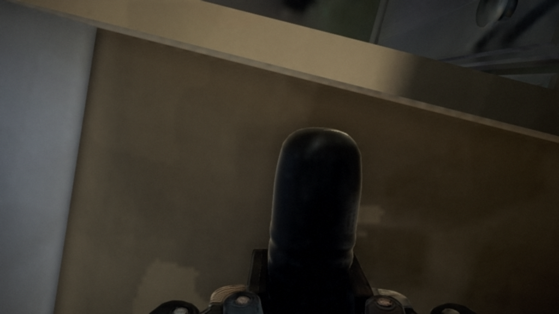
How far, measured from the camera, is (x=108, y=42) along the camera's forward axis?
0.18 m

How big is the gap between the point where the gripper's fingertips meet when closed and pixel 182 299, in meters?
0.07

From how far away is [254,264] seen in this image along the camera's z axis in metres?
0.15

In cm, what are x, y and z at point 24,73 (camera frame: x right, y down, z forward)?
(-8.9, -2.9, 13.9)

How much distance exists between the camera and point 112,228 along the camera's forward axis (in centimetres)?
19.8

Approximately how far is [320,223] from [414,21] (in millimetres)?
452

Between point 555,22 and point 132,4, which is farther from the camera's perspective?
point 555,22

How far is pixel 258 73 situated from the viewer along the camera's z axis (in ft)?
0.60

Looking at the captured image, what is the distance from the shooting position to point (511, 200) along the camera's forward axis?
190mm

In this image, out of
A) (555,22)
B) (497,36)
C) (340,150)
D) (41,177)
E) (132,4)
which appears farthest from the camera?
(497,36)

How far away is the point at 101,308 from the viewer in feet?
0.68

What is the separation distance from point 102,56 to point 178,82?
1.42 inches

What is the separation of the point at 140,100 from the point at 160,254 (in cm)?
7.6

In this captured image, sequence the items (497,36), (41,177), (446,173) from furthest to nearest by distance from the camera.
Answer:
(497,36)
(446,173)
(41,177)

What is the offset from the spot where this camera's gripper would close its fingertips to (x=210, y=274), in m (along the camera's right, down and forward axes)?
(-0.045, 0.010, 0.031)

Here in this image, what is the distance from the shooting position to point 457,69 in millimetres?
92

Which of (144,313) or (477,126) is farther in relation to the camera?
(144,313)

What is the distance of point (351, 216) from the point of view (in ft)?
0.44

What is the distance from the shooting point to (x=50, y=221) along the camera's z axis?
0.18m

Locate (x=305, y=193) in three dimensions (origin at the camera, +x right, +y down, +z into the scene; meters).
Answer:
(0.008, 0.012, 0.128)

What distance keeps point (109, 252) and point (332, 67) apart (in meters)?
0.16

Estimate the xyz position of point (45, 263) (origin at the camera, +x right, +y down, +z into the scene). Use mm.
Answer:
(-109, 50, 186)

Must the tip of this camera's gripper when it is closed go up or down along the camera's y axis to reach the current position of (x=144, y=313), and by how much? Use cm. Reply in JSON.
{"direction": "down", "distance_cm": 3.1}

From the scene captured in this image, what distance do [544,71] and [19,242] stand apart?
0.955 ft

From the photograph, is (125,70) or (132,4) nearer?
(132,4)

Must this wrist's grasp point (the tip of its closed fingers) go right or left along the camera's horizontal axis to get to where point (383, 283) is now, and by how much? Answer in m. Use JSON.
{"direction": "right", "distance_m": 0.042}

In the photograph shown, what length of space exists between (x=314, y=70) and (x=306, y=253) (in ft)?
0.22
